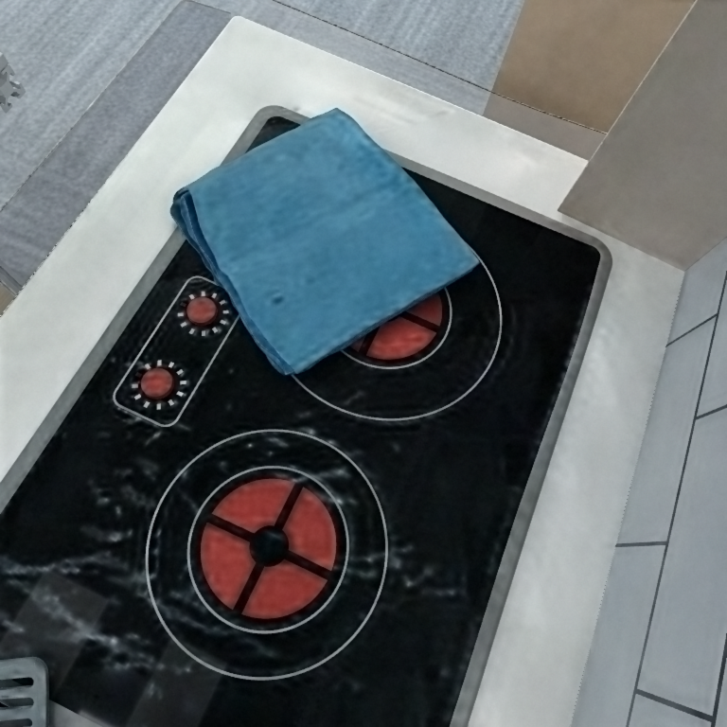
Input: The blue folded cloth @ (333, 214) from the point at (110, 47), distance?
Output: 1.232 m or so.
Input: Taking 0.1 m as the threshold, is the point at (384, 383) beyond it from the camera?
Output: Yes
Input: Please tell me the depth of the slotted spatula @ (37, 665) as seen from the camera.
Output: Around 0.184 m.
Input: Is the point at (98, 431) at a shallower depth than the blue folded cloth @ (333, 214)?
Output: Yes
